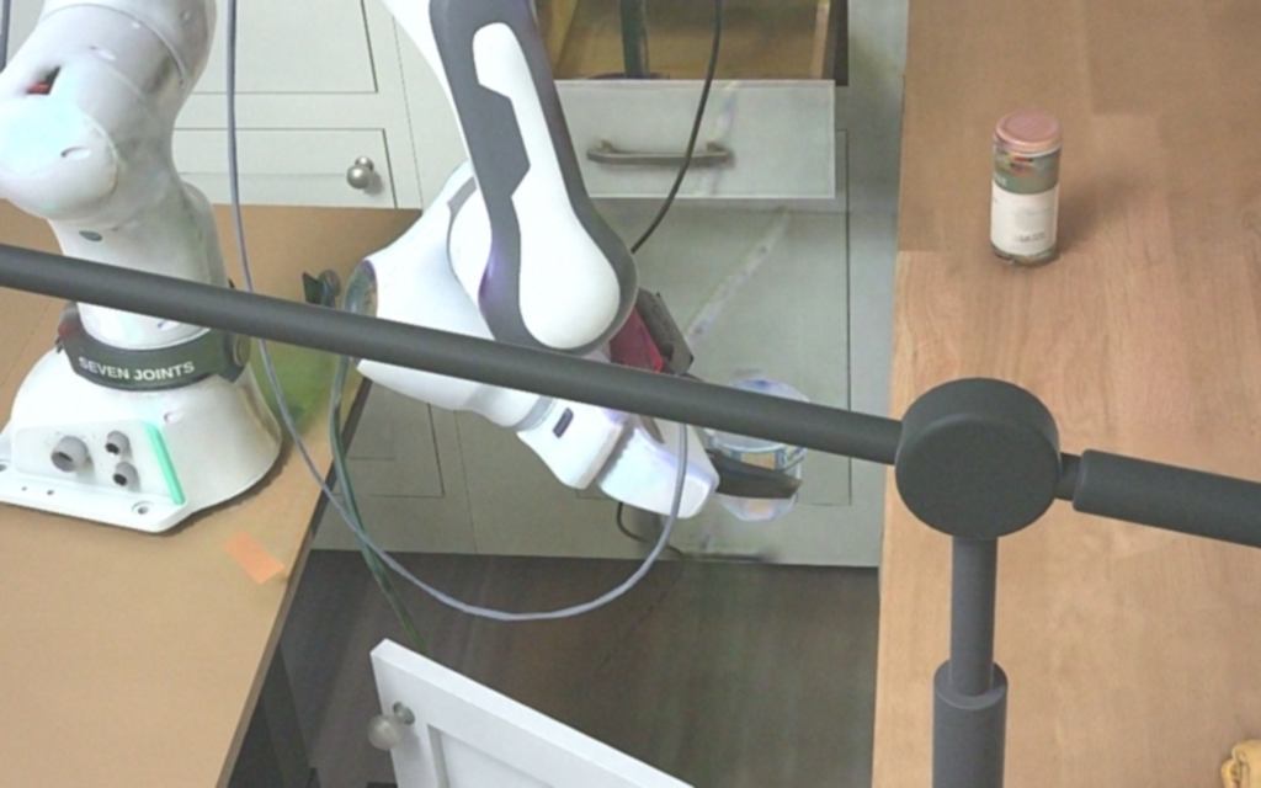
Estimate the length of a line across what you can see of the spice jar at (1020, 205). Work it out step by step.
Physical size: about 4.6 cm
Endpoints: (992, 204), (1057, 207)
Size in the image = sqrt((1057 - 992)^2 + (207 - 204)^2) = 65 px
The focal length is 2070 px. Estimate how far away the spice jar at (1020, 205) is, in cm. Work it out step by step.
Distance from the camera = focal length * physical size / size in the image = 2070 * 4.6 / 65 = 146.5 cm
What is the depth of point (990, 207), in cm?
159.6
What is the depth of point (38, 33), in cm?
136.7
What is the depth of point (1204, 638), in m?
1.211
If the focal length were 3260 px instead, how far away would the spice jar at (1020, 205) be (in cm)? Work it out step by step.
Distance from the camera = focal length * physical size / size in the image = 3260 * 4.6 / 65 = 230.7 cm
